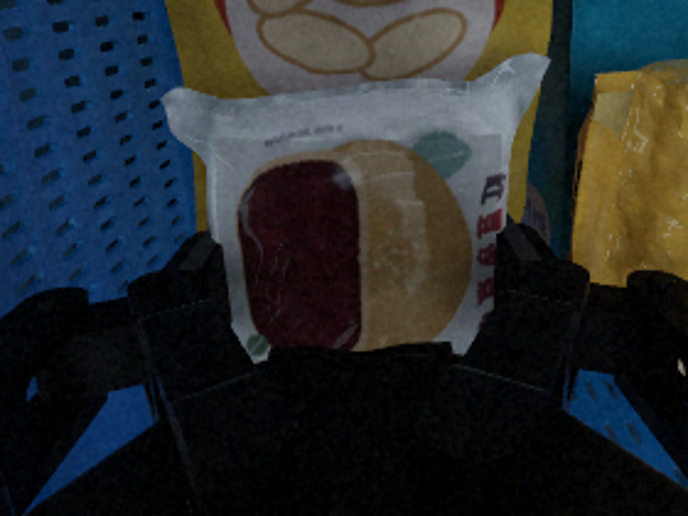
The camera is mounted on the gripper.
**Question:** Which has the larger depth value, the point at <615, 345> or the point at <89, 234>?
**Answer:** The point at <89, 234>.

**Question:** Which object lies further away from the lens, the point at <586, 460> or the point at <259, 197>?
**Answer:** The point at <259, 197>.

**Question:** The point at <411, 47> or the point at <124, 170>, farther from camera?
**Answer:** The point at <124, 170>.

**Question:** The point at <168, 77> — depth? A rough figure will do.
**Answer:** ~8 inches.

**Question:** Taking depth into account, what's the distance between the point at <586, 460> and the point at <89, 234>? A rough figure will do.
**Answer:** ~6 inches.

